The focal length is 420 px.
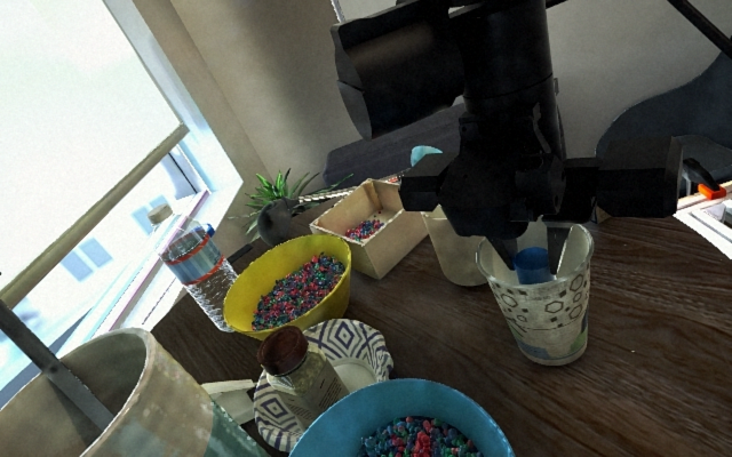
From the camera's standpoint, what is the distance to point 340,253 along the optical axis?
0.56 meters

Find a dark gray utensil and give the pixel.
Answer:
(42, 352)

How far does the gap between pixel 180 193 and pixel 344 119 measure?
0.76 metres

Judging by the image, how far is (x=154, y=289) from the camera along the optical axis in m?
1.22

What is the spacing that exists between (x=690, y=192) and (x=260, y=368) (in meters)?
0.87

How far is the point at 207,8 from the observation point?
1585 millimetres

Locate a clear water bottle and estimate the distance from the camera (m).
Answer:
(201,278), 0.531 m

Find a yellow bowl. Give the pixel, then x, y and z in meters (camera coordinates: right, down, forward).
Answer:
[312,280], at (-0.073, 0.071, 0.574)

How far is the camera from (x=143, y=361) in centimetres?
32.7

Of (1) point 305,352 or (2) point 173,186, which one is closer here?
(1) point 305,352

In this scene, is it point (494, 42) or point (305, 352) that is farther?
point (305, 352)

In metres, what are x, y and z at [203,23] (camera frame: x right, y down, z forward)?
(-0.629, -0.792, 1.614)

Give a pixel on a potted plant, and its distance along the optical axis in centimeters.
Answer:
(268,195), 158.4 centimeters

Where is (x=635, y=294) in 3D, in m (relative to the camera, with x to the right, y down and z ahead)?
(0.257, 0.063, 0.399)

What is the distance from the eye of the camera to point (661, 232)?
17.56 inches

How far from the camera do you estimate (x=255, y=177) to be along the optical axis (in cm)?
181.9

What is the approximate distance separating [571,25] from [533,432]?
1690mm

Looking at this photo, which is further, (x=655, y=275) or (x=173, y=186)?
(x=173, y=186)

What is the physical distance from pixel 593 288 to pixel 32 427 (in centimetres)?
49.0

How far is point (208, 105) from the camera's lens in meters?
1.61

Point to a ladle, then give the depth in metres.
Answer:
[276,232], 0.701 metres

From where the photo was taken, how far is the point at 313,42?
1.65m
